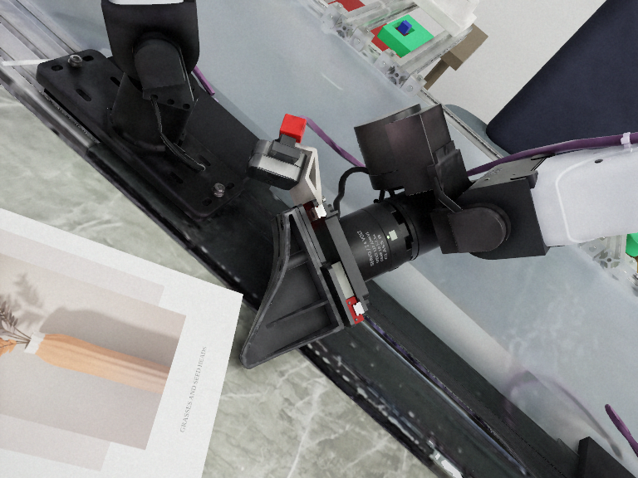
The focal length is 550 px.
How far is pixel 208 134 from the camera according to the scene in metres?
0.544

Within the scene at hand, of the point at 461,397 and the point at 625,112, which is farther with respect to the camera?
the point at 625,112

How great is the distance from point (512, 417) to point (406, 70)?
532mm

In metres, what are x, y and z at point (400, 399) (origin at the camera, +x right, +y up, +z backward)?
(0.072, -0.141, -0.482)

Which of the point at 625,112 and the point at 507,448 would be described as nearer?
the point at 507,448

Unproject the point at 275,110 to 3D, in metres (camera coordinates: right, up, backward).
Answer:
(-0.052, 0.152, -0.649)

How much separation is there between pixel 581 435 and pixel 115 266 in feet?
1.627

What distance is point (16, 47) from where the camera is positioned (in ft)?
1.660

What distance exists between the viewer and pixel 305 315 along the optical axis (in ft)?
1.399

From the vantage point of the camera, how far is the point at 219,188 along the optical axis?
49.2 cm

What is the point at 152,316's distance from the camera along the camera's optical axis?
1.196 feet

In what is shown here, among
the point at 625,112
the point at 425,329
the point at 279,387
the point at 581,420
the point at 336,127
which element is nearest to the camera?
the point at 279,387

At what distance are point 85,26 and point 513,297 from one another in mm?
569

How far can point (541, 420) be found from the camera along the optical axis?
1.825 feet

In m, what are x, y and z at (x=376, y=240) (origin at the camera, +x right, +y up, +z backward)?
(0.045, -0.001, -0.427)

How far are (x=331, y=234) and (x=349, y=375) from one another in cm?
13.7

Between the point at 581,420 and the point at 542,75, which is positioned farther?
the point at 542,75

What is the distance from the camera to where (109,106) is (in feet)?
1.576

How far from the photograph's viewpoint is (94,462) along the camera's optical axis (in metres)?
0.301

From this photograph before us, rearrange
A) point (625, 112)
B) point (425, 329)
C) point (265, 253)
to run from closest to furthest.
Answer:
point (265, 253)
point (425, 329)
point (625, 112)

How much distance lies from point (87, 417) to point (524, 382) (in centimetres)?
44.1

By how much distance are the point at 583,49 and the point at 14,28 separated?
1262mm

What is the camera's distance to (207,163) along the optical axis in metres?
0.515
